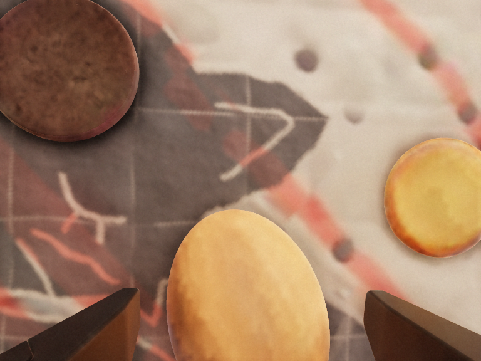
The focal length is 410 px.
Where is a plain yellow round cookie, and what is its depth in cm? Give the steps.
Position in the image: (439, 167)
Opposite edges: (432, 139), (432, 256)
Size in pixels = 256 - 139 = 117 px
True size ≈ 4.1 cm
Distance from the camera = focal length × true size / size in pixels = 410 × 4.1 / 117 = 14.4 cm
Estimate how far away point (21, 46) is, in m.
0.12
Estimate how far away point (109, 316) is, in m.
0.08
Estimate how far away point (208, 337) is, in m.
0.09
